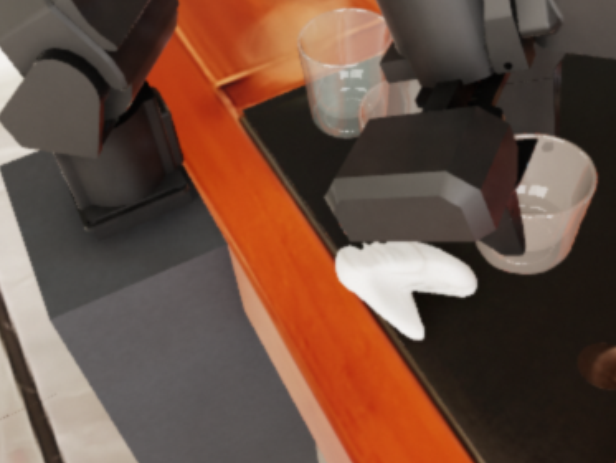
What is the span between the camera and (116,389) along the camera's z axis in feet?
1.600

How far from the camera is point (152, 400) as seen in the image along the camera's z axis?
51.5 centimetres

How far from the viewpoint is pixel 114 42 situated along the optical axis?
0.342m

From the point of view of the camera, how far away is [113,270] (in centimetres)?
43.6

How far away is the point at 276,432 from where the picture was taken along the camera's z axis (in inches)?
24.66

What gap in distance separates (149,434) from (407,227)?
1.109 feet

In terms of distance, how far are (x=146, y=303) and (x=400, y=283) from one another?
0.151 metres

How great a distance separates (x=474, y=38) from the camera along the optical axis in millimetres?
292

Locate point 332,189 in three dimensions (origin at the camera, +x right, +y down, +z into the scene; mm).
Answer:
(8, -15, 285)

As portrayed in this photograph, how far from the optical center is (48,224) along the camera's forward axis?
0.464 meters

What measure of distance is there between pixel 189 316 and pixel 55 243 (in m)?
0.091

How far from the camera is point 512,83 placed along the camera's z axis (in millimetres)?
367

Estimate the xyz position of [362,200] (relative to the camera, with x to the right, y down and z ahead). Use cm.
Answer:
(1.9, -1.0, 27.6)

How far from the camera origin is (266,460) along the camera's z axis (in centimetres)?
65.4

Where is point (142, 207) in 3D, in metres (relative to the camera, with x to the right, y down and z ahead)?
(-0.096, -0.013, 0.444)
